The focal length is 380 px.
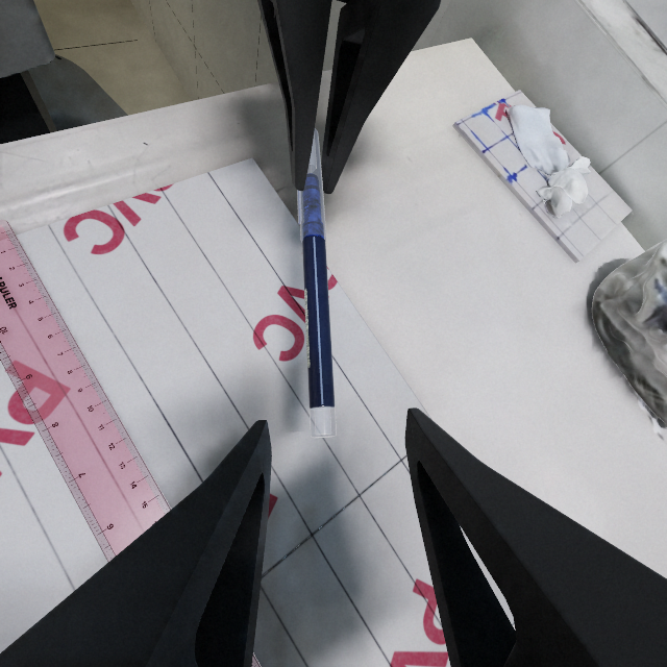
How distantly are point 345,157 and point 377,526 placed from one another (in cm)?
17.6

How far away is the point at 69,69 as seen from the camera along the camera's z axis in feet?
2.206

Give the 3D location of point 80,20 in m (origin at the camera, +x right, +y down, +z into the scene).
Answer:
(-0.772, -0.957, 1.155)

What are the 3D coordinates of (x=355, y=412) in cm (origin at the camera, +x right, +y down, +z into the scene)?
(1.2, 4.4, 20.9)

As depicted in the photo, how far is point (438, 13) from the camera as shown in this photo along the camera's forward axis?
41.2cm

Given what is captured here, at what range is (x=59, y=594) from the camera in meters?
0.151

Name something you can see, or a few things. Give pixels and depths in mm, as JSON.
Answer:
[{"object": "small white grid board", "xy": [600, 205], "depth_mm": 331}, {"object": "crumpled tissue", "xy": [572, 181], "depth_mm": 303}, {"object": "white cloth", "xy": [537, 119], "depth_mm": 328}, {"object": "blue pen", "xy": [319, 408], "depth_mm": 137}]

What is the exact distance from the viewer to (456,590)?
8.5 cm

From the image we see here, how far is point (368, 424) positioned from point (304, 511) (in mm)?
55

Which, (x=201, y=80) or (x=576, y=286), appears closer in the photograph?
(x=576, y=286)

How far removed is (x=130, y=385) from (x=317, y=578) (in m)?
0.128

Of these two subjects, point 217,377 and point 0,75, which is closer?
point 217,377

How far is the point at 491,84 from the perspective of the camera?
352mm

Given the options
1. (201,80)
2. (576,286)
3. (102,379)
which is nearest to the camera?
(102,379)

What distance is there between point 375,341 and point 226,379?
0.089 meters

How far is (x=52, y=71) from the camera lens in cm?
63.6

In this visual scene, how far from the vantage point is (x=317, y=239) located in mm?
159

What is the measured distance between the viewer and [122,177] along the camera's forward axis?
221 mm
